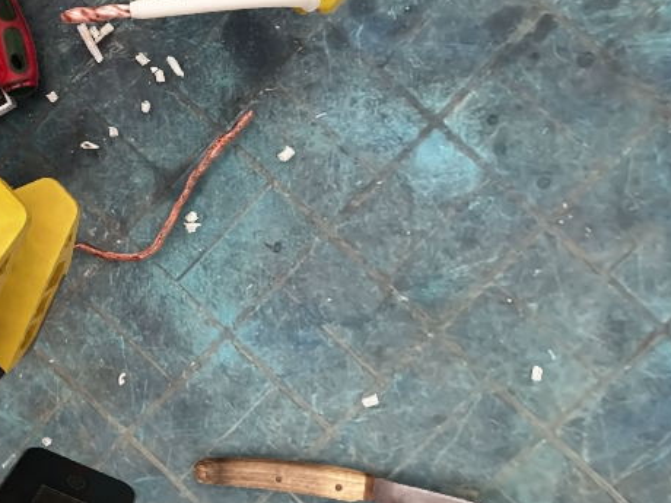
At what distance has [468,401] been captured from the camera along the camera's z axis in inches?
14.70

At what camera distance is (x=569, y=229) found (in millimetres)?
373

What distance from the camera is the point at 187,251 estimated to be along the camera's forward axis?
0.33m

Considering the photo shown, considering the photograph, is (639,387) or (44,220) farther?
(639,387)

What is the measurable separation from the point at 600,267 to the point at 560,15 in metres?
0.15

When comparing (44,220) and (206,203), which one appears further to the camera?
(206,203)

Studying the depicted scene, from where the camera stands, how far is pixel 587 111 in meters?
0.37

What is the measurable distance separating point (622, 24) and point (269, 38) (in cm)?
20.0

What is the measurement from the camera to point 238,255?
13.37 inches

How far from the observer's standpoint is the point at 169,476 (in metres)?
0.35

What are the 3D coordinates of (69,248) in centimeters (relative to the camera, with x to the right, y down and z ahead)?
(-9.0, -0.1, 16.7)

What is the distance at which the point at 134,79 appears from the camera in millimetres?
317

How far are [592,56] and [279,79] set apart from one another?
17.9cm

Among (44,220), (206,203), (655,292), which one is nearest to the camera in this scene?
(44,220)

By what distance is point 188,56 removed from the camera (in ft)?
1.06

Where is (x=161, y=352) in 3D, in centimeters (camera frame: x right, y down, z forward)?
(-11.5, 6.4, 33.7)

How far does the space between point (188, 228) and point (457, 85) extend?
0.18 m
